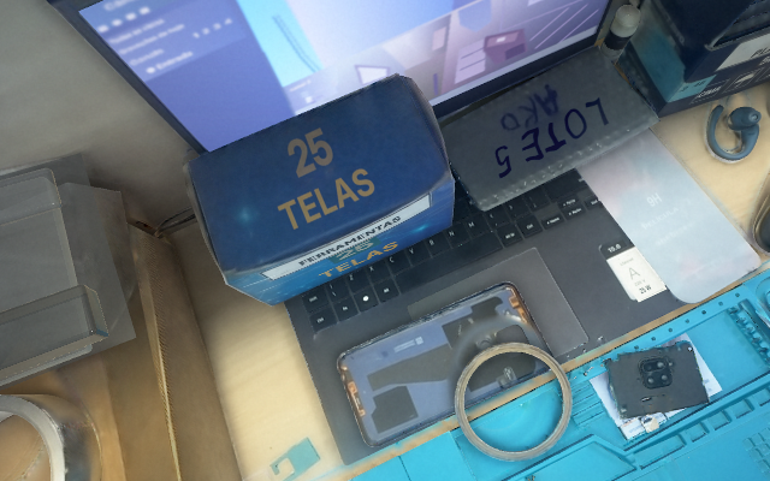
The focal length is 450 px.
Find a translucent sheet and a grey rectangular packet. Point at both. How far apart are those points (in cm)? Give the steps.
Translucent sheet: at (688, 224), depth ≈ 37.2 cm
Grey rectangular packet: at (529, 143), depth ≈ 40.1 cm
Offset across the image ≈ 14.2 cm
Depth offset = 40.1 - 37.2 = 2.9 cm
Straight-line distance = sqrt(offset across the image^2 + depth offset^2) = sqrt(14.2^2 + 2.9^2) = 14.5 cm
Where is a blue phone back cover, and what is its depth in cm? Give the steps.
Pixel: (391, 376)
Opposite edges: (350, 404), (535, 321)
Apparent size = sqrt((535 - 350)^2 + (404 - 321)^2) = 203 px
Physical size ≈ 16.2 cm
Depth = focal length * physical size / apparent size = 450 * 16.2 / 203 = 35.9 cm
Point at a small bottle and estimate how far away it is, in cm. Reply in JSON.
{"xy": [622, 16], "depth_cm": 38.1}
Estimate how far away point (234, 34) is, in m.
0.263
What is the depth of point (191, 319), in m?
0.405
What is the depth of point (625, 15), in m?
0.381
